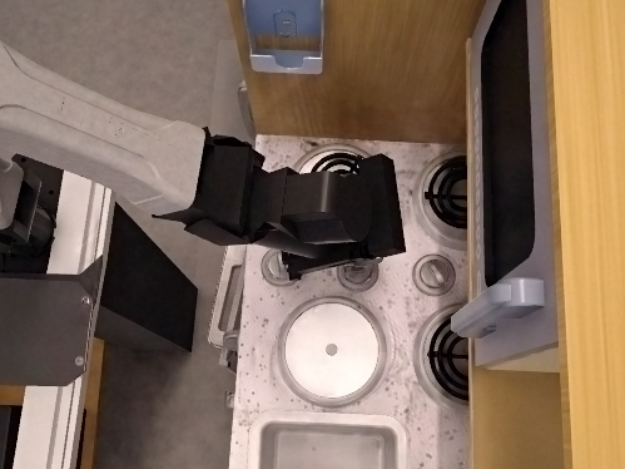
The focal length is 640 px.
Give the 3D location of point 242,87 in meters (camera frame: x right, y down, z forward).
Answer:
(-0.092, -0.193, 0.842)

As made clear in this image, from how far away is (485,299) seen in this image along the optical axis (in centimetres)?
39.6

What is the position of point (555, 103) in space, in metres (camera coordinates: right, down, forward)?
(0.139, -0.075, 0.366)

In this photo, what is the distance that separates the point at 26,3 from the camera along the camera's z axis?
163.2 centimetres

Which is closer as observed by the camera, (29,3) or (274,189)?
(274,189)

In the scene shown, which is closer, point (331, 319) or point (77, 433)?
point (77, 433)

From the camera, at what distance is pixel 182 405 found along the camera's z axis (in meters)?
1.352

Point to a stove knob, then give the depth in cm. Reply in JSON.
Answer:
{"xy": [433, 279], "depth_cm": 78.4}

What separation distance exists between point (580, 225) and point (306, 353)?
47.2 centimetres

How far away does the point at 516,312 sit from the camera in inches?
15.35

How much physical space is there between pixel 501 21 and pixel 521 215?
182 millimetres

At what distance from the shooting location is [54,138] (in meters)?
0.407

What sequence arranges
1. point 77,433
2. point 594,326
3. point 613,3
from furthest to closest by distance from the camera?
point 77,433, point 613,3, point 594,326

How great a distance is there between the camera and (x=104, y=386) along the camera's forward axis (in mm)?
1365

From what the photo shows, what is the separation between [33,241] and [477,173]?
493 mm

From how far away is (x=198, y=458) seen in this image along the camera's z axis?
1322 millimetres

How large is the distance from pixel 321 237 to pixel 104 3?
4.438 feet

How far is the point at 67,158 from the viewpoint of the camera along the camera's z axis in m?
0.432
